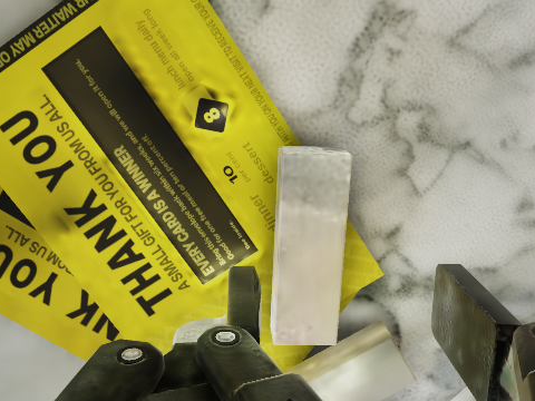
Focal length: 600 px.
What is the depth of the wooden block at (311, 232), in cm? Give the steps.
Physical size ≈ 7.7 cm
Edge pixels: (306, 345), (315, 147)
Size in pixels = √((315 − 306)² + (345 − 147)²) = 198 px
Depth = focal length × physical size / size in pixels = 600 × 7.7 / 198 = 23.3 cm
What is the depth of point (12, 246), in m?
0.235
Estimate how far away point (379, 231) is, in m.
0.237
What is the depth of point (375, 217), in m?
0.235
